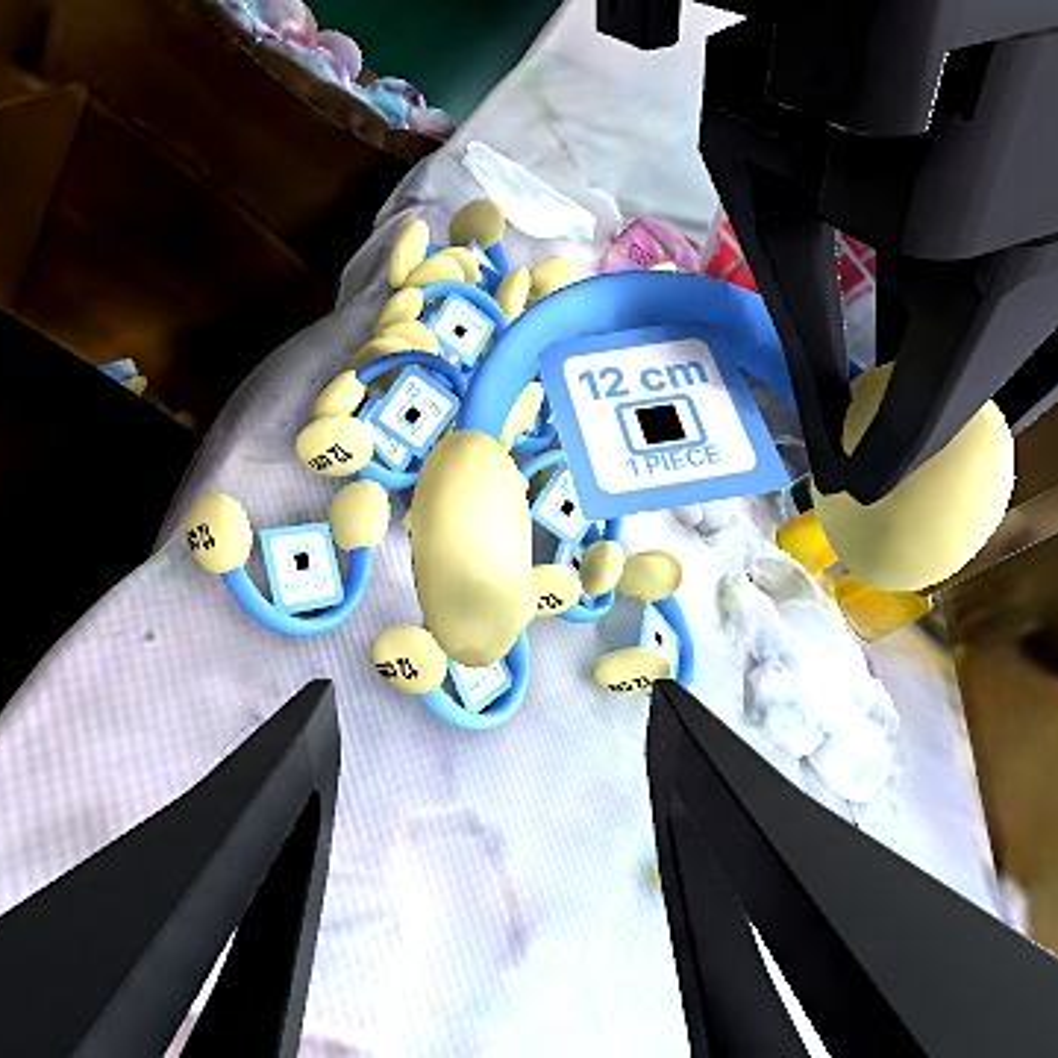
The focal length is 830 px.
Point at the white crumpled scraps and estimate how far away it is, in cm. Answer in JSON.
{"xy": [824, 724], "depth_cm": 63.4}
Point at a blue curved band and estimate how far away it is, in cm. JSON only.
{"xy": [668, 439], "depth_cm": 16.9}
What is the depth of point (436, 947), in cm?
41.1
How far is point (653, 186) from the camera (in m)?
1.029
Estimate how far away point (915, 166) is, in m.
0.088
